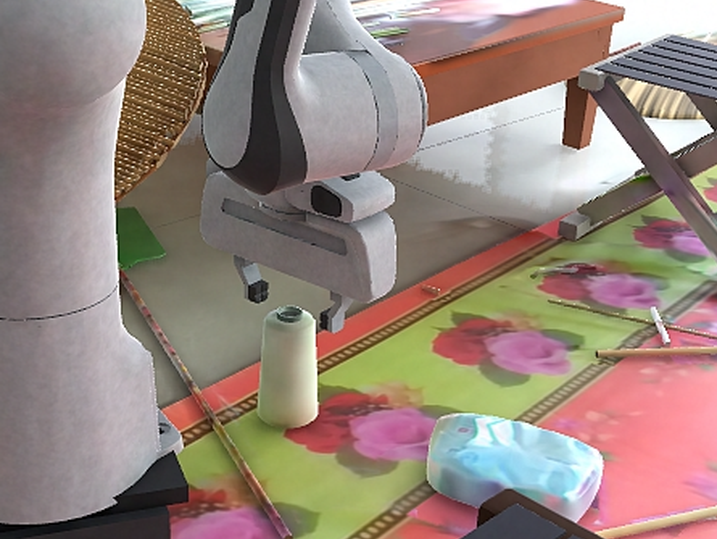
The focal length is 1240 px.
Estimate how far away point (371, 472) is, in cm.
114.2
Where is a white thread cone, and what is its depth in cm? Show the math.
Pixel: (281, 371)
Endpoints: (287, 307), (287, 427)
Apparent size = 427 - 307 = 120 px
Actual size: about 11.5 cm
Distance from the camera = focal length * actual size / apparent size = 1240 * 11.5 / 120 = 118.8 cm
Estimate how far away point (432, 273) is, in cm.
154.0
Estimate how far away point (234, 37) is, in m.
0.904
